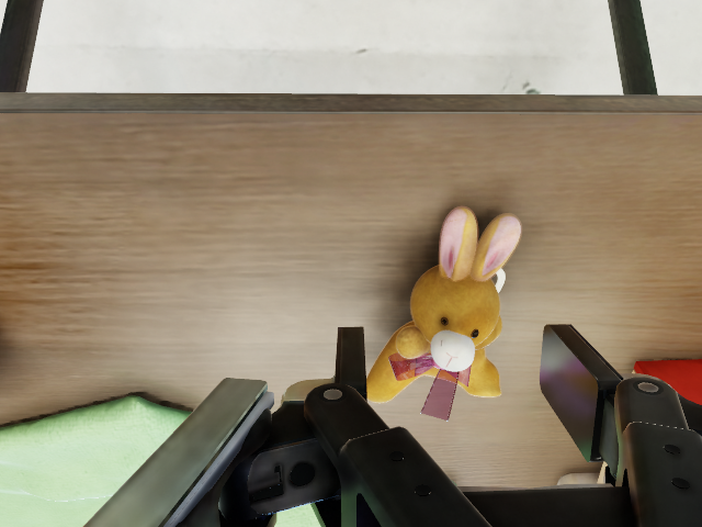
- Camera-to-orange bunny doll seen at (456, 348) range?
- About 201 mm.
- Is the surface at (273, 456) at a shallower depth than the surface at (377, 314)?
- Yes.
- Could you figure out which of the surface at (403, 90) and the surface at (156, 328) is farther away?
- The surface at (403, 90).
- Which has more distance from the camera: the surface at (213, 107) or the surface at (393, 318)?
- The surface at (393, 318).
- How far does the surface at (156, 328) sit from the orange bunny doll seen at (456, 348)?
- About 129 mm.
